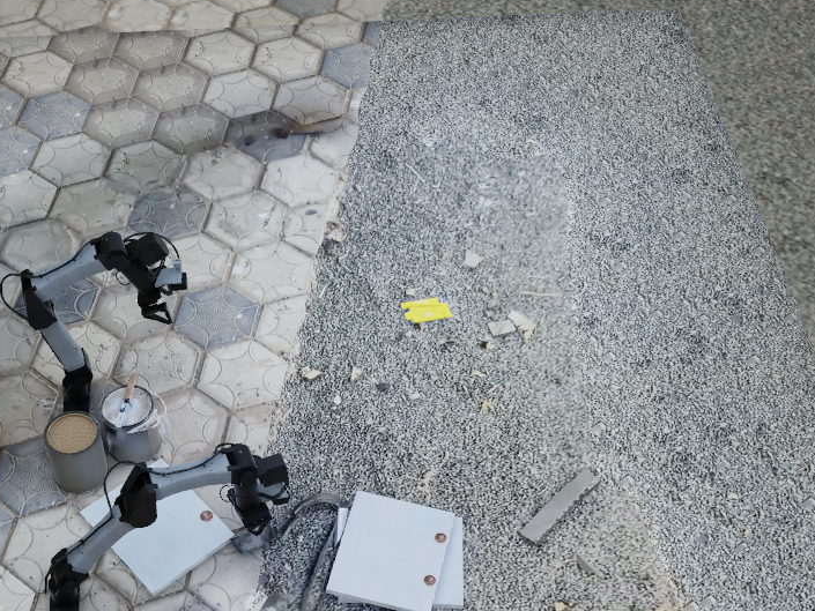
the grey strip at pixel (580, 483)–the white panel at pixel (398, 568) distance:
0.55 metres.
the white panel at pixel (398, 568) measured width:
0.25 metres.
